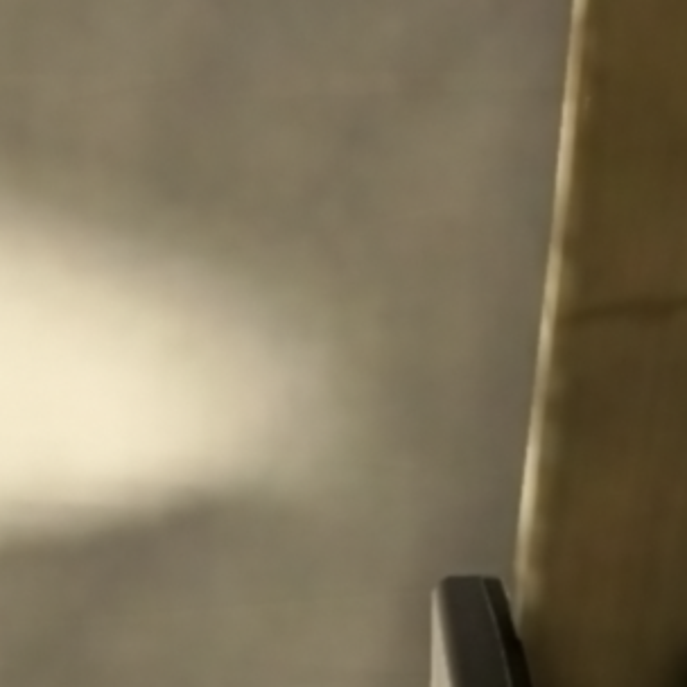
Depth-wise, which is further back, pixel (590, 32) or pixel (188, 12)?
Answer:
Pixel (188, 12).
Depth-wise, which is further back, pixel (224, 102) or pixel (629, 518)?
Answer:
Pixel (224, 102).
Depth-wise, which is further back, pixel (645, 658) or pixel (87, 579)?
Answer:
Pixel (87, 579).
What's the camera's distance to pixel (236, 77) (millimetres)?
Answer:
200 millimeters.
Please give distance of pixel (87, 579) from pixel (188, 12). (in millimetres)
Answer:
72 millimeters.
Report the point-to-point distance between pixel (590, 32) and pixel (645, 658). (in millimetres)
Answer:
56 millimeters.
Calculate the distance from pixel (224, 102) to pixel (629, 518). (in millimetres)
Answer:
77 millimeters.
